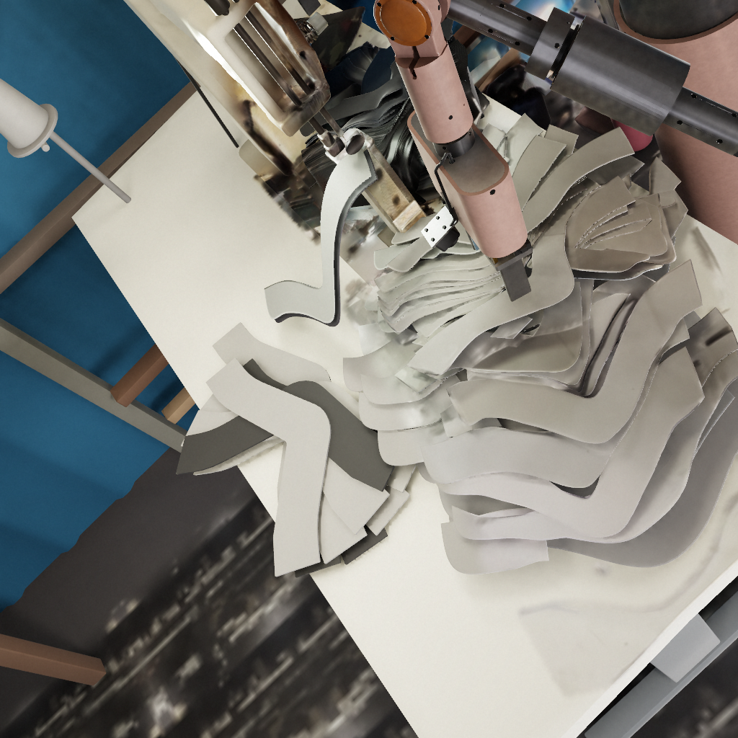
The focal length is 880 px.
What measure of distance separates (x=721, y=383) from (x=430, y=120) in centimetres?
36.9

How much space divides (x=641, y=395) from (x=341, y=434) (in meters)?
0.363

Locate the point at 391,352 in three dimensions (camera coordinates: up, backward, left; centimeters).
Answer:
(2.0, -104.1, -2.7)

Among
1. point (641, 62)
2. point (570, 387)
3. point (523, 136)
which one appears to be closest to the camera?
point (641, 62)

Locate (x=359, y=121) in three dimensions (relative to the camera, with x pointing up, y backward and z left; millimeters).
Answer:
(334, -1189, 12)

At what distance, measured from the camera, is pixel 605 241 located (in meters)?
0.924

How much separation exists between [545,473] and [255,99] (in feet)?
1.627

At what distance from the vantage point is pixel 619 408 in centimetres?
83.7

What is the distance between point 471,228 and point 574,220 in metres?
0.235

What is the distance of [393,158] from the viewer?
1113 mm

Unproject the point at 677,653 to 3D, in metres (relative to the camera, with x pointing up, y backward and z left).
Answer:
(-0.427, -1.321, -0.462)

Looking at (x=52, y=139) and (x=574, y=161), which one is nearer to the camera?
(x=574, y=161)

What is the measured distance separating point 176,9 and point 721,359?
646 millimetres

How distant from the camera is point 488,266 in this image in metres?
0.959

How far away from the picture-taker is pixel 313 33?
92.4 centimetres

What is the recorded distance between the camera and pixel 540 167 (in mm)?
1047

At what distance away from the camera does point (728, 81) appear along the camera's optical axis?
41.23 inches

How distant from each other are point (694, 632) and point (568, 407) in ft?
2.087

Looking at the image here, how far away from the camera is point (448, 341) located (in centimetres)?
94.3

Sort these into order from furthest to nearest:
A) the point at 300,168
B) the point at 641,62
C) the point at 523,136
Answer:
the point at 300,168 → the point at 523,136 → the point at 641,62

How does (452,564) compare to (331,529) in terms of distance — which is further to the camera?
(331,529)

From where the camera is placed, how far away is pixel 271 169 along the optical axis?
1357 millimetres

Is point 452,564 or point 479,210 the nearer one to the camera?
point 479,210
